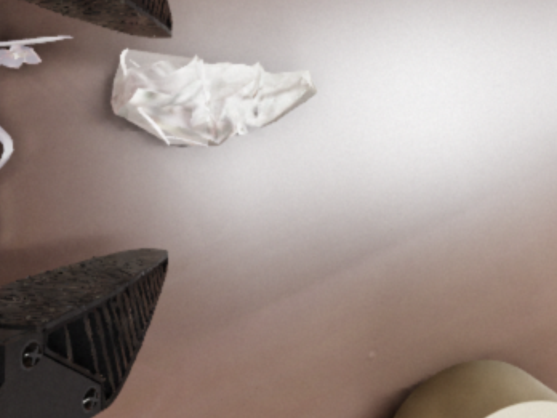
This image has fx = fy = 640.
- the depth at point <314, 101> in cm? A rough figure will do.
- Roughly 27cm.
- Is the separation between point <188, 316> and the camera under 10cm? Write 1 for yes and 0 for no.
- 0
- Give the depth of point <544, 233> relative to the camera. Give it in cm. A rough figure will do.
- 29cm.
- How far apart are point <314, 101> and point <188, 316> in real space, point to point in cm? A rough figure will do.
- I get 10cm.
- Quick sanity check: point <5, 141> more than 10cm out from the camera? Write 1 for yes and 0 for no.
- 1
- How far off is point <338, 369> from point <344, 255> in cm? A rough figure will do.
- Just about 5cm.
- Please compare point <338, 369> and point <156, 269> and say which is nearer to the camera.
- Pretty sure it's point <156, 269>.
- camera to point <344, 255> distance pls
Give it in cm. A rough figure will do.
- 27cm, roughly.
